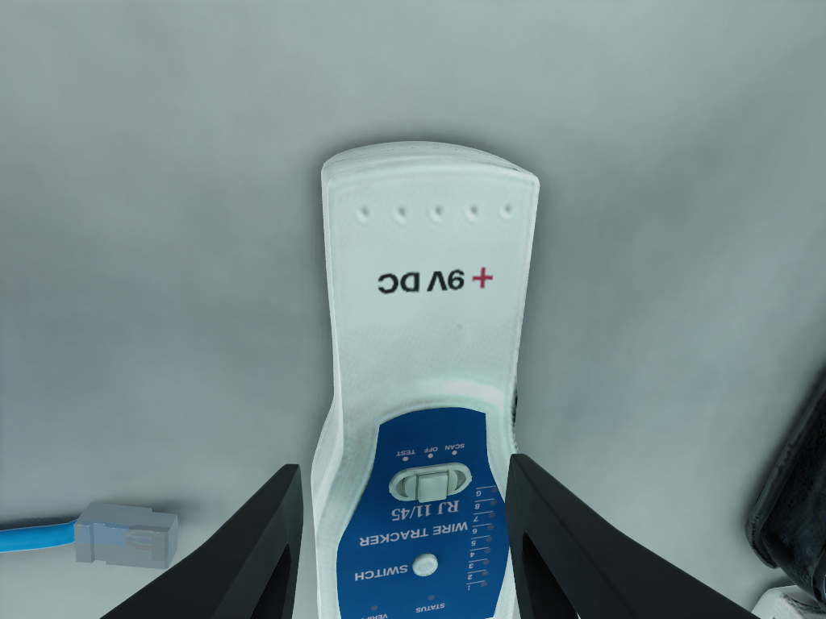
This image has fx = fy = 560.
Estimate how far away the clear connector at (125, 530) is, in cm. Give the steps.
Physical size: about 1.4 cm
Edges: (122, 565), (128, 506)
Apparent size = sqrt((128 - 122)^2 + (565 - 506)^2) = 59 px
Distance from the camera = focal length * physical size / apparent size = 560 * 1.4 / 59 = 13.3 cm
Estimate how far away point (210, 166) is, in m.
0.12
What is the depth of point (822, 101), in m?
0.14
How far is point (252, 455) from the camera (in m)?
0.15
